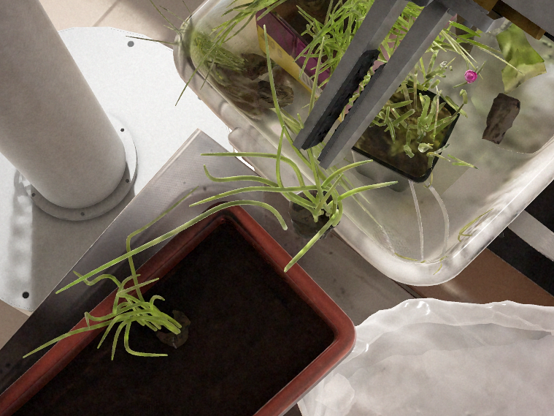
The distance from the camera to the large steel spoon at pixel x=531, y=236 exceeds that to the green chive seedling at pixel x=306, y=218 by 132 millimetres.
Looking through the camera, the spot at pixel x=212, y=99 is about 667 millimetres away.
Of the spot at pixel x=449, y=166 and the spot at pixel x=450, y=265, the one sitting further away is the spot at pixel x=449, y=166.
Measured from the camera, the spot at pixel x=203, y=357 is 649 millimetres away.
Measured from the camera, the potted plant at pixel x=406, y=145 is 610 millimetres away.
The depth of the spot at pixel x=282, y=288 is 659 millimetres.
